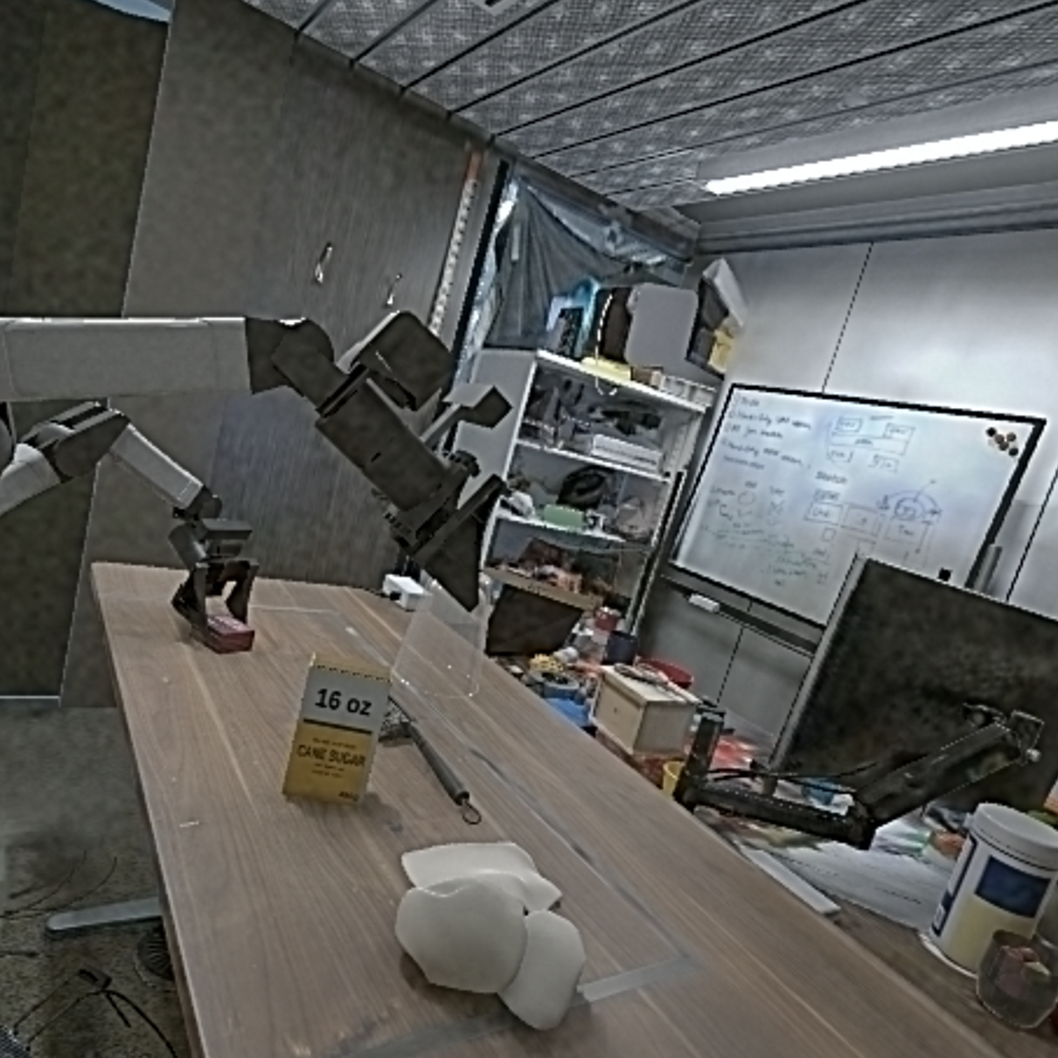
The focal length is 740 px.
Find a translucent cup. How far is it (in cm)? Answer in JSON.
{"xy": [437, 645], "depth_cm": 65.5}
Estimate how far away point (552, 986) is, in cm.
62.1
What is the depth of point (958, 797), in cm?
128.7
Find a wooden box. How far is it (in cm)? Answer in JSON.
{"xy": [641, 706], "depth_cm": 130.1}
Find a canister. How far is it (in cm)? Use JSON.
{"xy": [1021, 853], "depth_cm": 97.8}
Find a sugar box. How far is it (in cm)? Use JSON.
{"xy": [351, 741], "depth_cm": 86.7}
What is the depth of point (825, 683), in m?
1.163
